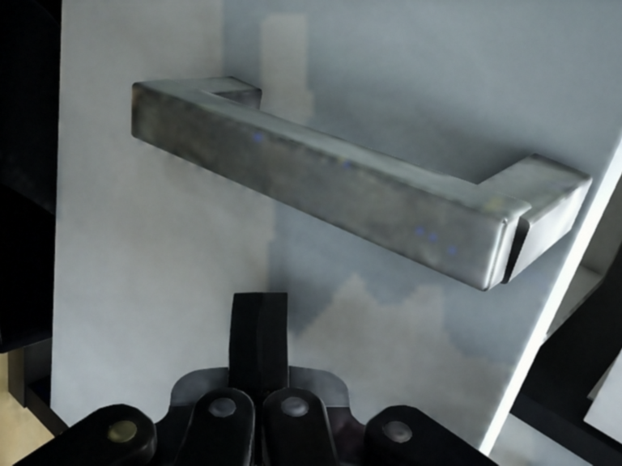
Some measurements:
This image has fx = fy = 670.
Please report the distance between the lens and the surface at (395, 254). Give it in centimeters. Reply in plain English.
Estimated at 14.9 cm.
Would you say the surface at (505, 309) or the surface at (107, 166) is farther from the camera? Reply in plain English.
The surface at (107, 166) is deeper.
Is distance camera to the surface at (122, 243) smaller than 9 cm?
nope
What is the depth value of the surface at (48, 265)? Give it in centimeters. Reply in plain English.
Roughly 36.6 cm.
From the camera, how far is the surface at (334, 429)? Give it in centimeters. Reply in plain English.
It's 12.8 cm away.
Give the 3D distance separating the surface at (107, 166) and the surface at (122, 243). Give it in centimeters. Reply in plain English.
I get 2.6 cm.
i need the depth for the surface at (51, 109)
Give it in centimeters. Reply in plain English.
Around 42.6 cm.
